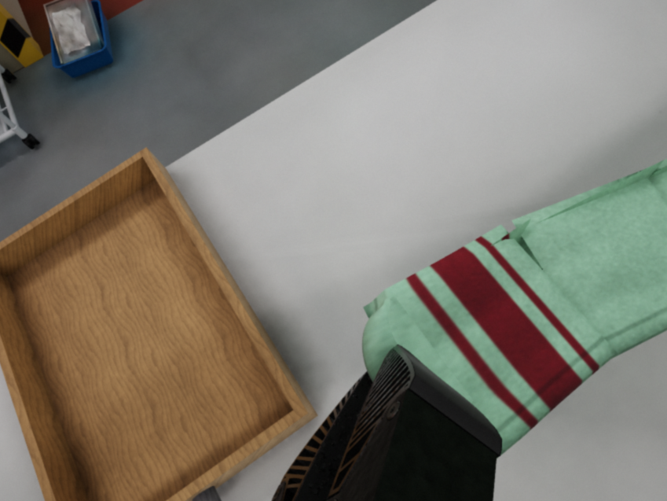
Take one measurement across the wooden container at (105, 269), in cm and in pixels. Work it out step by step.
Physical size: about 20.5 cm
Edges: (20, 426), (241, 290)
Apparent size = sqrt((241 - 20)^2 + (426 - 290)^2) = 259 px
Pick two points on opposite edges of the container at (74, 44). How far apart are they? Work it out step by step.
Physical size: about 21.1 cm
Edges: (50, 37), (108, 28)
Apparent size = sqrt((108 - 50)^2 + (37 - 28)^2) = 59 px
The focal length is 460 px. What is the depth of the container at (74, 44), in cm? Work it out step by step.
Depth = focal length * physical size / apparent size = 460 * 21.1 / 59 = 164.5 cm
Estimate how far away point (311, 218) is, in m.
0.431
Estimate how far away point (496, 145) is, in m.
0.425
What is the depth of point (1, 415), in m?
0.413
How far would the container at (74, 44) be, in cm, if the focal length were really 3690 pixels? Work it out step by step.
Depth = focal length * physical size / apparent size = 3690 * 21.1 / 59 = 1319.6 cm
